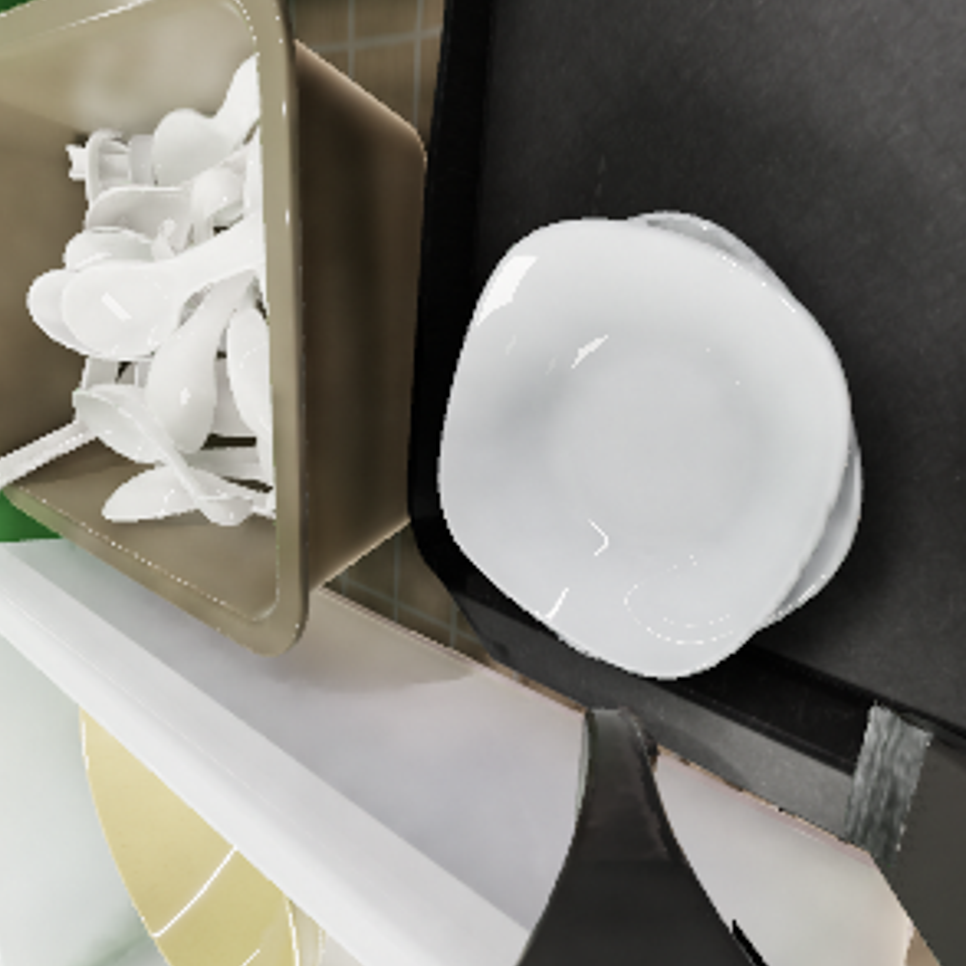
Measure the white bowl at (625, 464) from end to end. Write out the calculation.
True span ≈ 12.5 cm
Opposite edges: (548, 623), (731, 256)
Apparent span = √((731 − 548)² + (623 − 256)²) = 410 px
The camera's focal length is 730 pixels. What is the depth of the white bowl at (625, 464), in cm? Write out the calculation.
Depth = focal length × true span ÷ apparent span = 730 × 12.5 ÷ 410 = 22.3 cm
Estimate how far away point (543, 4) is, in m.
0.236
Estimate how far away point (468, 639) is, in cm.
33.4
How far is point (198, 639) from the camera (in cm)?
31.7
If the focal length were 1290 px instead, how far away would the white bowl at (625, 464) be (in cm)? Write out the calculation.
Depth = focal length × true span ÷ apparent span = 1290 × 12.5 ÷ 410 = 39.3 cm
